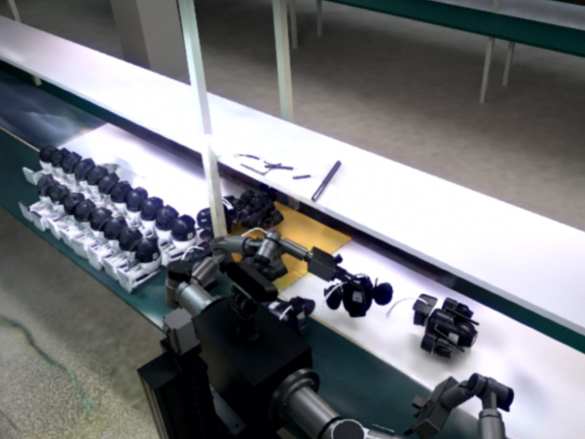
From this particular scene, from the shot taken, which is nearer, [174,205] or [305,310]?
[305,310]

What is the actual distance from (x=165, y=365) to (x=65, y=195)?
1506 mm

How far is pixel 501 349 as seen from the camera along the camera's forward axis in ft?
6.661

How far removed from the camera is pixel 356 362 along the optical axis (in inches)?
79.57

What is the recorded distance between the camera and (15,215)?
9.186ft

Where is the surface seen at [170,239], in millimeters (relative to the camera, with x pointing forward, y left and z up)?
(2534, 503, -85)

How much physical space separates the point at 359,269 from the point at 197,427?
3.409 feet

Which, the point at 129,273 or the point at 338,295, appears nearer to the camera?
the point at 338,295

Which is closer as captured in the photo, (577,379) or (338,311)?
(577,379)

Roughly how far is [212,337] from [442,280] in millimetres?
1059

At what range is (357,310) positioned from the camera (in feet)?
6.550

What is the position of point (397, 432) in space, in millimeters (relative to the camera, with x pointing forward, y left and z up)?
(1810, -308, -625)

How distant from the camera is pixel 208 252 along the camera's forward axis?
2.284 meters

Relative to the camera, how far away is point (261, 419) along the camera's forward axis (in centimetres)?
152.9

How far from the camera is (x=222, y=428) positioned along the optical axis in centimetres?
155.9

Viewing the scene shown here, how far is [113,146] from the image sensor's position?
3.241m

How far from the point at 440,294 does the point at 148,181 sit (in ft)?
4.898
